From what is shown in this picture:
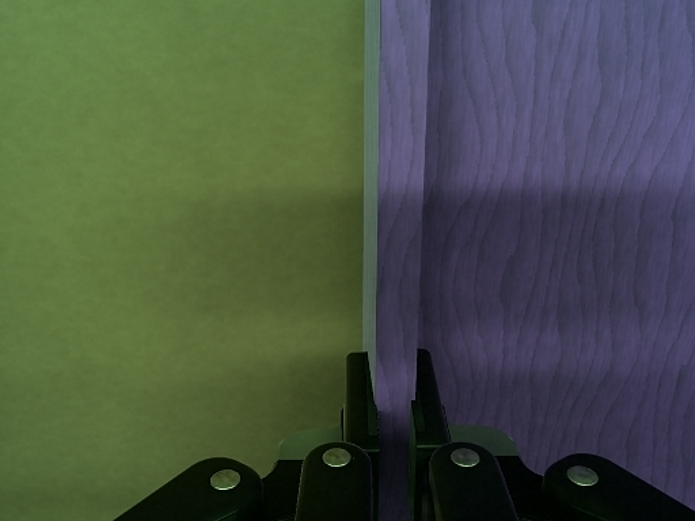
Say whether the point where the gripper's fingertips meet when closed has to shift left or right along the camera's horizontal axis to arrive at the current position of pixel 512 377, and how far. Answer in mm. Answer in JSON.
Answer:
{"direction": "right", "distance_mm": 33}

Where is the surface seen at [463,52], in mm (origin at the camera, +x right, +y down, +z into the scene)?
(24, -44, 151)

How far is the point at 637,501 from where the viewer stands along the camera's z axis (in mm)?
111

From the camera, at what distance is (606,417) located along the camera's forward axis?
0.188 m

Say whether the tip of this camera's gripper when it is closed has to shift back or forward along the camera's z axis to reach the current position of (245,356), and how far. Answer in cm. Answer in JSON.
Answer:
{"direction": "forward", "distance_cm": 4.3}

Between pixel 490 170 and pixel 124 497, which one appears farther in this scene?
pixel 124 497

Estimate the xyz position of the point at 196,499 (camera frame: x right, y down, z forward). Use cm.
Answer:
(-2.4, 3.8, 11.2)

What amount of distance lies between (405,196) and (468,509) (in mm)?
53

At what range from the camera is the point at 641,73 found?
0.506ft

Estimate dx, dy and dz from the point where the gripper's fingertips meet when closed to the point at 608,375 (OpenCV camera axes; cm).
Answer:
(5.7, -0.1, 1.4)

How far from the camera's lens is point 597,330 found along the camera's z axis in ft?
0.583

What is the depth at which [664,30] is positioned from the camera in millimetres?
151

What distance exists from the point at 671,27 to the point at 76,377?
0.182 m

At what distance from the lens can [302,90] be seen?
0.182m

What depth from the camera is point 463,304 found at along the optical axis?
17.3 centimetres

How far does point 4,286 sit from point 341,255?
0.314ft

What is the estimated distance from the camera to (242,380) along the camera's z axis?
8.43 inches

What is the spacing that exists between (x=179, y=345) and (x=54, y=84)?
3.10 inches

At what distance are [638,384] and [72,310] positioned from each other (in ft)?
0.512

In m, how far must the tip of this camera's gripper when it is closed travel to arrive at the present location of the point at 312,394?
0.052

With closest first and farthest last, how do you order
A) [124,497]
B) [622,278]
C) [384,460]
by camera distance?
[384,460] → [622,278] → [124,497]

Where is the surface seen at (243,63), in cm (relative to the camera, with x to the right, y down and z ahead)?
(-2.6, -4.9, 17.9)

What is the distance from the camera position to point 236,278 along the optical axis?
0.202 meters

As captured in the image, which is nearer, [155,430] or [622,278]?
[622,278]

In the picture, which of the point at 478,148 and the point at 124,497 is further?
the point at 124,497

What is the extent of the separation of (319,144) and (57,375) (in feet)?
0.345

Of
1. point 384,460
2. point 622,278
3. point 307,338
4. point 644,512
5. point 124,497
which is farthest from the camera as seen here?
point 124,497
